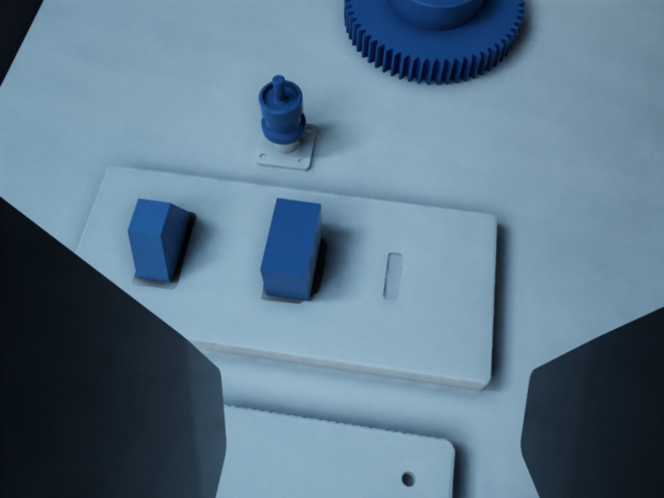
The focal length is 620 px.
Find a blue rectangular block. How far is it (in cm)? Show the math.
Location: (283, 244)
Edge pixels: (282, 297), (300, 201)
Size in the image = sqrt((300 - 282)^2 + (297 - 201)^2) = 98 px
Physical size: about 2.6 cm
Distance = focal length * physical size / size in the image = 620 * 2.6 / 98 = 16.4 cm
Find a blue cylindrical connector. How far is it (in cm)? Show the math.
Location: (283, 119)
Edge pixels: (260, 112), (303, 107)
Size in the image = sqrt((303 - 260)^2 + (112 - 107)^2) = 43 px
Physical size: about 1.2 cm
Distance = focal length * physical size / size in the image = 620 * 1.2 / 43 = 17.3 cm
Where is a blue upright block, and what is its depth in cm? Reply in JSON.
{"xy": [166, 227], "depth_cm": 16.1}
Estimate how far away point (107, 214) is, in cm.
17.9
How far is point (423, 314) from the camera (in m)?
0.165
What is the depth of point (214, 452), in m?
0.068
